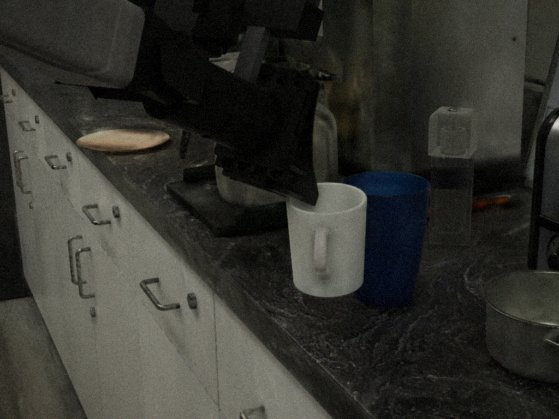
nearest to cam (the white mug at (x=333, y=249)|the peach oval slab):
the white mug
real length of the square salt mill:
10.4 centimetres
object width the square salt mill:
4.7 centimetres
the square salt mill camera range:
102.6 centimetres
